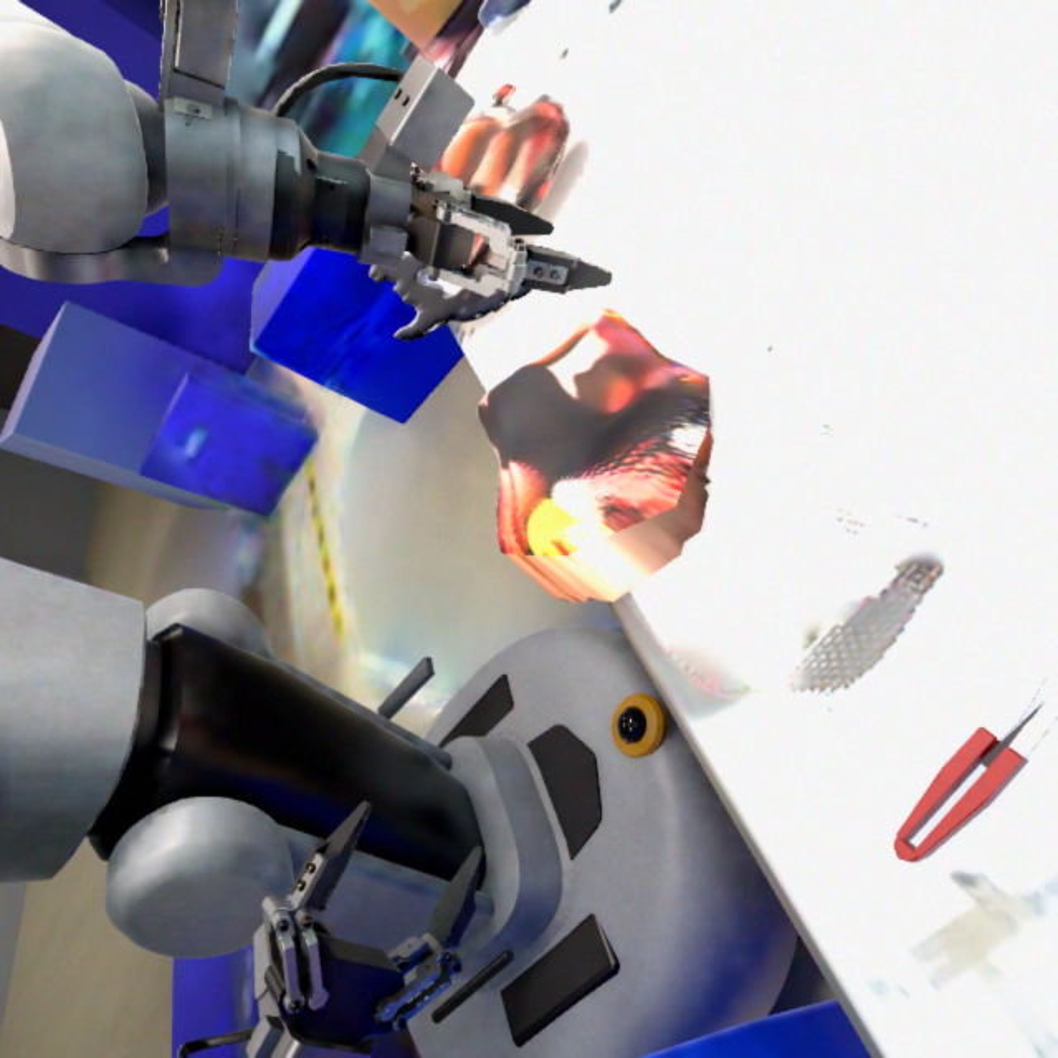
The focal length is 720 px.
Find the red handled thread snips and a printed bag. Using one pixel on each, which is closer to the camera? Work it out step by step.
Red handled thread snips: at (966, 809), depth ≈ 31.4 cm
Printed bag: at (574, 462), depth ≈ 55.2 cm
Comparison: 31.4 < 55.2
Answer: red handled thread snips
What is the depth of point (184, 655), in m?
0.555
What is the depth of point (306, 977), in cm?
39.8
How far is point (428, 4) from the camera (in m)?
1.077
